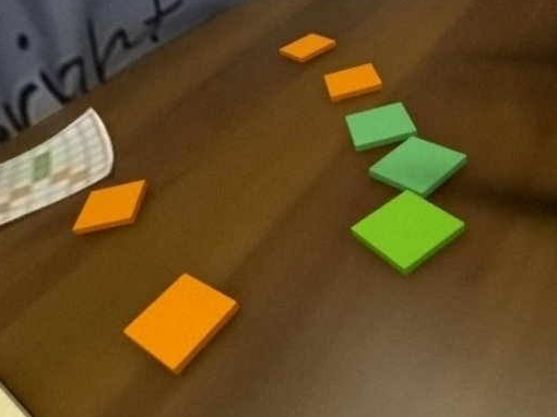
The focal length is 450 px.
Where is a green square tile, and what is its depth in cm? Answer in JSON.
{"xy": [382, 130], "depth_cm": 18.8}
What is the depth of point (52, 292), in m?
0.163
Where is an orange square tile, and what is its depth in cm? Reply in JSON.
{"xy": [356, 82], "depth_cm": 22.5}
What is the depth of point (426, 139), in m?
0.183
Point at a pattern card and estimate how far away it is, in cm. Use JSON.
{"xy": [40, 174], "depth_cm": 23.2}
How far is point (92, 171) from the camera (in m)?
0.220
